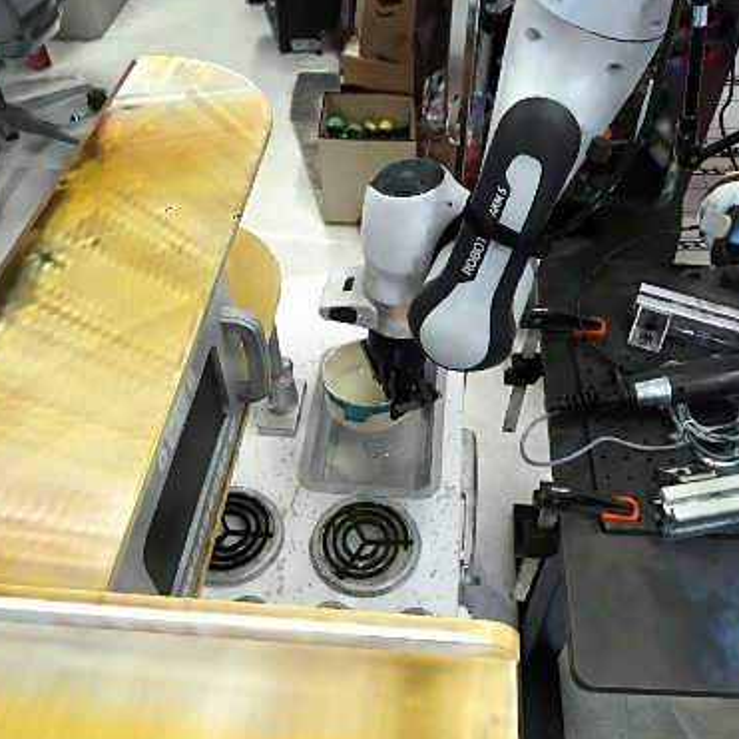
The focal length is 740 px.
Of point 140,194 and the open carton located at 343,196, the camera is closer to point 140,194.
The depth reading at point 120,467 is 465 mm.
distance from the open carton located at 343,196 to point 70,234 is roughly 1592 mm
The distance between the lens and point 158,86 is 776 mm.
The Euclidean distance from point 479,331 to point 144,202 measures 304 mm.
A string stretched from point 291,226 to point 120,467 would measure 1830 mm.
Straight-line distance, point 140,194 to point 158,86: 184 mm.
